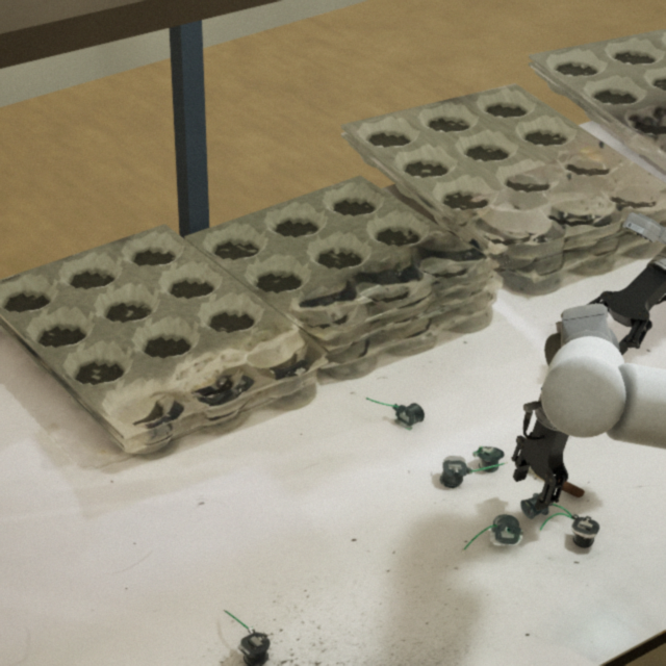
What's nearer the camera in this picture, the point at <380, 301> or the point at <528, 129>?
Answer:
point at <380, 301>
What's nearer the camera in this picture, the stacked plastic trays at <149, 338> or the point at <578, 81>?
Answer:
stacked plastic trays at <149, 338>
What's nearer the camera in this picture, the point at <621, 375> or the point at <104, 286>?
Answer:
point at <621, 375>
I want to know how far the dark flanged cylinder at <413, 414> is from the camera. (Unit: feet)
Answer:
7.6
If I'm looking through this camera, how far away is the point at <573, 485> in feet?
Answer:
7.2
